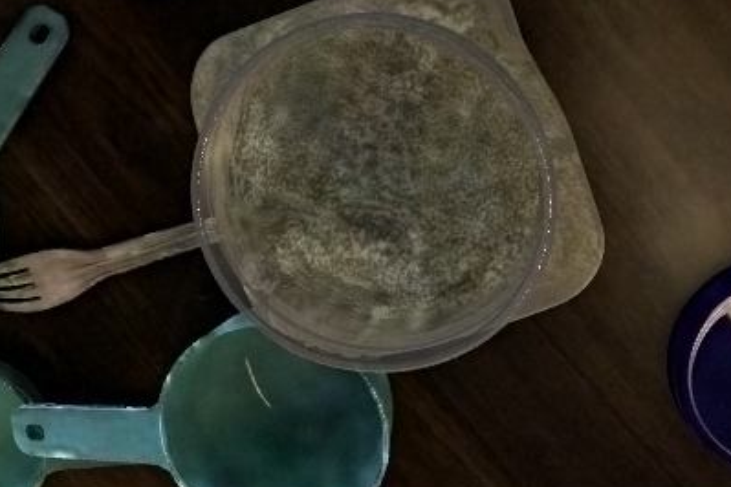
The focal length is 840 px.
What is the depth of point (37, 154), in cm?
37.3
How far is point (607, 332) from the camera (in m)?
0.352
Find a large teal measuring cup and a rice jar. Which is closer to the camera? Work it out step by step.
Large teal measuring cup: pixel (275, 467), depth ≈ 36.7 cm
Rice jar: pixel (360, 107), depth ≈ 22.6 cm
Depths: 22.6 < 36.7
Closer to the camera: rice jar
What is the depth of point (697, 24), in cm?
32.0
